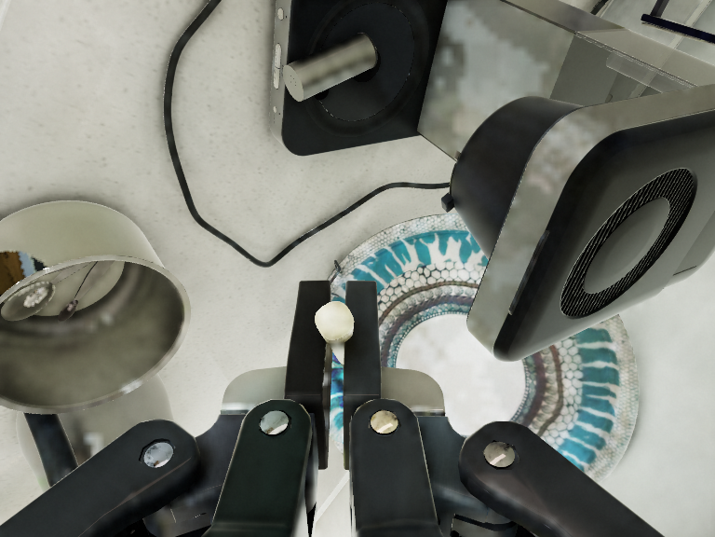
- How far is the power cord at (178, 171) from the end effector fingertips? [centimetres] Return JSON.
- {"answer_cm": 41.5}
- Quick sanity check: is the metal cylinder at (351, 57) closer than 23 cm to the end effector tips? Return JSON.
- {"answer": false}
